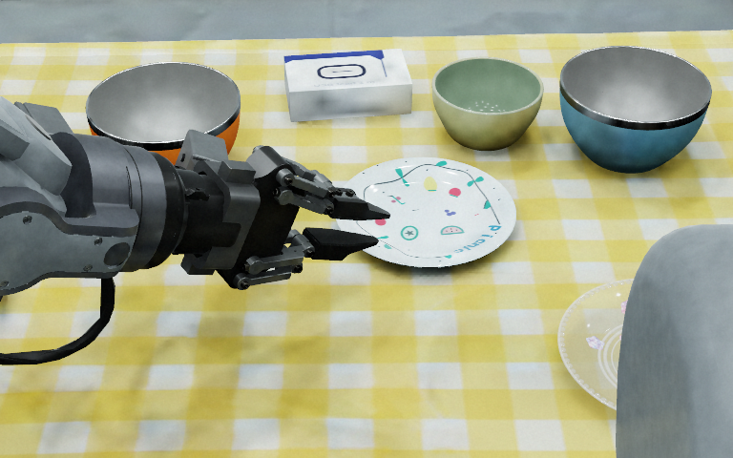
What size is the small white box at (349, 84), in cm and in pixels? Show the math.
Real span: about 11.1 cm
Edge pixels: (285, 89), (411, 80)
Apparent span = sqrt((411 - 285)^2 + (89 - 80)^2) = 126 px
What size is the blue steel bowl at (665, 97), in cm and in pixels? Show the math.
Real span: about 11.5 cm
Edge pixels: (561, 109), (707, 109)
Apparent span = 707 - 561 = 146 px
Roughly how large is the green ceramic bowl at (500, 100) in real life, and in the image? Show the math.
Real span: about 8.9 cm
Edge pixels: (433, 103), (541, 103)
Apparent span = 541 - 433 = 108 px
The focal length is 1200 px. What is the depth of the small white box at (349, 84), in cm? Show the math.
Distance from the camera = focal length * real span / apparent span = 1200 * 11.1 / 126 = 105.7 cm
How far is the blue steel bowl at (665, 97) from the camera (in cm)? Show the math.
Distance from the camera = focal length * real span / apparent span = 1200 * 11.5 / 146 = 94.5 cm
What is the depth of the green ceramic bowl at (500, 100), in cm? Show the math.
Distance from the camera = focal length * real span / apparent span = 1200 * 8.9 / 108 = 98.9 cm
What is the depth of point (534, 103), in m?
0.98
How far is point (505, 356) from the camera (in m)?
0.82
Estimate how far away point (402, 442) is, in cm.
76.0
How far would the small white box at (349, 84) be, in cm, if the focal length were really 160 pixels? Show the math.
Distance from the camera = focal length * real span / apparent span = 160 * 11.1 / 126 = 14.1 cm
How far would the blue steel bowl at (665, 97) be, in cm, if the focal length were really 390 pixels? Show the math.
Distance from the camera = focal length * real span / apparent span = 390 * 11.5 / 146 = 30.7 cm
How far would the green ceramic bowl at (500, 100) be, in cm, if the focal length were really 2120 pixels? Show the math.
Distance from the camera = focal length * real span / apparent span = 2120 * 8.9 / 108 = 174.7 cm
